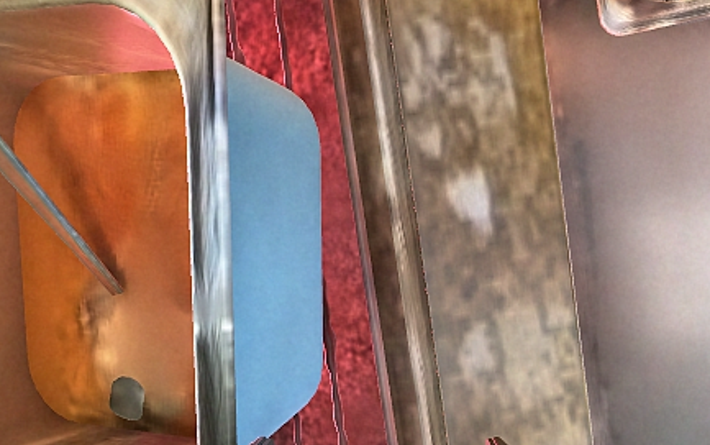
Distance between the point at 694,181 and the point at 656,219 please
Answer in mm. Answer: approx. 34 millimeters
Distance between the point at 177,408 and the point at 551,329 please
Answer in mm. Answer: approx. 161 millimeters
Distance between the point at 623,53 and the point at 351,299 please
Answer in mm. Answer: approx. 261 millimeters
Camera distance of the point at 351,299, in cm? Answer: approx. 49.8 centimeters
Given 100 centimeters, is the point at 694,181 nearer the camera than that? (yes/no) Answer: yes
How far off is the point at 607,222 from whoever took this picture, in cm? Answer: approx. 44.6 centimeters
